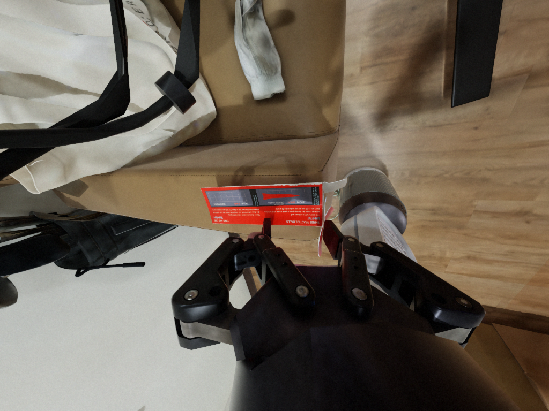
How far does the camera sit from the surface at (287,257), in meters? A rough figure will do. 0.09 m
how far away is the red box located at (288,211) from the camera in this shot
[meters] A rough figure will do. 0.16 m
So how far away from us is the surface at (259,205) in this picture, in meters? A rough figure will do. 0.17 m
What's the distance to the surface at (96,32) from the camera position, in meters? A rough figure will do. 0.20 m
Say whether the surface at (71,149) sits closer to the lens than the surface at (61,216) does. yes
